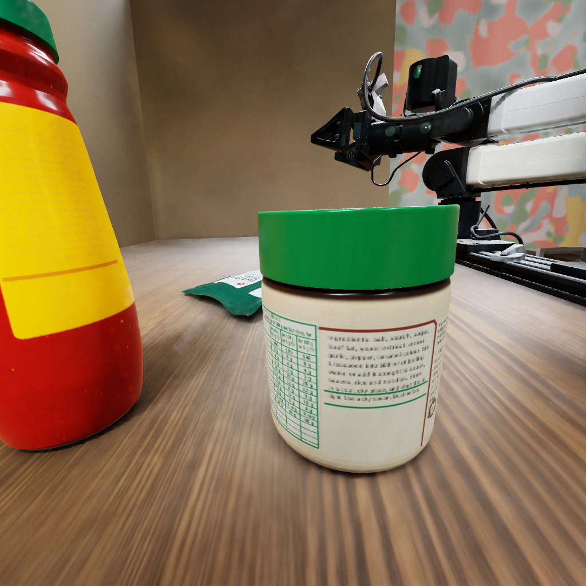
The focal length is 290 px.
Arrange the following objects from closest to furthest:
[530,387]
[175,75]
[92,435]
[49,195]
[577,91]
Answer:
[49,195], [92,435], [530,387], [577,91], [175,75]

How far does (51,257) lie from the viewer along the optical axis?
0.315 feet

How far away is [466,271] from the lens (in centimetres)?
38.4

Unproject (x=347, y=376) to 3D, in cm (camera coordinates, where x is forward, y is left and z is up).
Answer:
(8.3, -1.5, -2.4)

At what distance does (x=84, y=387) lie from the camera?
0.11m

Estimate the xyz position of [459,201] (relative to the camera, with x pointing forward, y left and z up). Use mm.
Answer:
(456, -262, 144)

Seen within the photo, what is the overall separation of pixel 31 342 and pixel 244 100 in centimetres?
107.0

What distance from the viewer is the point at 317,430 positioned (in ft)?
0.30

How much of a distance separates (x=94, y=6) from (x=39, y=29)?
0.99m

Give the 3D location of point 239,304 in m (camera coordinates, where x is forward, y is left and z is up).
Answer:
(0.266, 0.049, -0.011)

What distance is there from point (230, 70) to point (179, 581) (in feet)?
3.85

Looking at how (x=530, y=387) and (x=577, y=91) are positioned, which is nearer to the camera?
(x=530, y=387)

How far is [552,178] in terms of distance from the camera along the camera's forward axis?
379 mm

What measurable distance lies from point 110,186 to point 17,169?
85.7cm

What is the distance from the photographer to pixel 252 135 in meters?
0.97

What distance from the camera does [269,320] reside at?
0.10 m

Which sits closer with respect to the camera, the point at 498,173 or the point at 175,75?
the point at 498,173

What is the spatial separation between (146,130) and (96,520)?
115.8 cm

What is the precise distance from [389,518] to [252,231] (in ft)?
3.34

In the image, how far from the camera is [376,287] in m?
0.07

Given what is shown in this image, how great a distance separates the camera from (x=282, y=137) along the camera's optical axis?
3.184ft

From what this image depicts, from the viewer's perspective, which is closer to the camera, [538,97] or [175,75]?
[538,97]

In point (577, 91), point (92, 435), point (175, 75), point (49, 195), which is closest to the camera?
point (49, 195)
